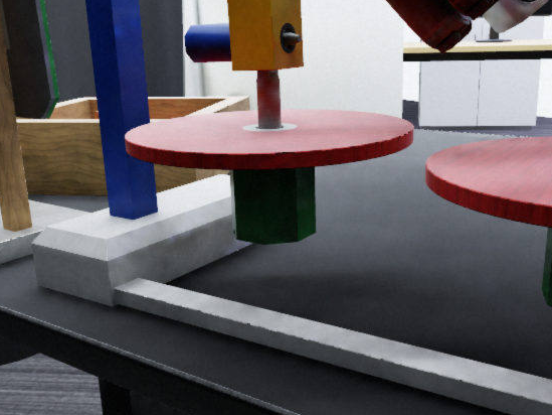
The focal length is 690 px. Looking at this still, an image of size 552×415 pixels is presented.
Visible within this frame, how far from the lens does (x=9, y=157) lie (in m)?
0.402

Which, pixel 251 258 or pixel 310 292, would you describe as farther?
pixel 251 258

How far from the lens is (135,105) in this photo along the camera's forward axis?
0.348 meters

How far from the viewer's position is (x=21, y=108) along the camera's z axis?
0.404 meters

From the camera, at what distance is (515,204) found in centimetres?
18.7

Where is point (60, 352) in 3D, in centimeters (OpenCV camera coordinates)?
(-10.2, 6.9, 32.5)

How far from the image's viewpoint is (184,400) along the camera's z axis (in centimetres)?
27.7

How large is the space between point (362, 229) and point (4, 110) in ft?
0.733

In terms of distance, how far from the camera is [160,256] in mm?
347

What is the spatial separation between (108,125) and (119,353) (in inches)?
4.83

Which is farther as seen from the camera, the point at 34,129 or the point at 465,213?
the point at 34,129

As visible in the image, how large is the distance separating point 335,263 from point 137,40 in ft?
0.506

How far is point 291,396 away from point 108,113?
0.586 feet

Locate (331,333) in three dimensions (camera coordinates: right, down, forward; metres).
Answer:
(0.022, 0.050, 0.267)

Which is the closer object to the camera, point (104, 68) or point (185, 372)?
point (185, 372)

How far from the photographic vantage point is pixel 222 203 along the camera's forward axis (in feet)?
1.280

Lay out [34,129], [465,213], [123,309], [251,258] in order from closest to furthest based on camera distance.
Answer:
[123,309], [251,258], [465,213], [34,129]

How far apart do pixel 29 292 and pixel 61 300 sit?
0.92 inches

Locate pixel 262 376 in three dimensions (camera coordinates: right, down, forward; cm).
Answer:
(-0.5, 6.4, 25.7)

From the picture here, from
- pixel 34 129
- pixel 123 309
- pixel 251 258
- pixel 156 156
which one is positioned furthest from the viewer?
pixel 34 129

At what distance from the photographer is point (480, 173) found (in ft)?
0.721

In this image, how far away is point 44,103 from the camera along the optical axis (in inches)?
15.32

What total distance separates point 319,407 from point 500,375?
2.48 inches
